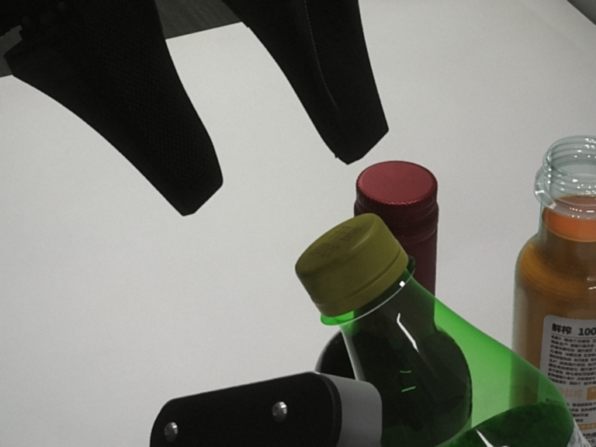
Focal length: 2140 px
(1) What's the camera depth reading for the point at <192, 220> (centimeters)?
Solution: 116.0 cm
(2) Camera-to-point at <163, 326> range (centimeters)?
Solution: 108.3 cm
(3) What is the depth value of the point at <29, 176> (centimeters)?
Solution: 119.8 cm
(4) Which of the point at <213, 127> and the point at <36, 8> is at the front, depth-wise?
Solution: the point at <36, 8>
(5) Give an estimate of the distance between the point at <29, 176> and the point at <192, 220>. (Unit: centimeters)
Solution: 10.4 cm
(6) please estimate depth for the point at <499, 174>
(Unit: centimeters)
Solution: 119.4 cm
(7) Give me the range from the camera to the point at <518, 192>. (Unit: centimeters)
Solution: 117.9 cm
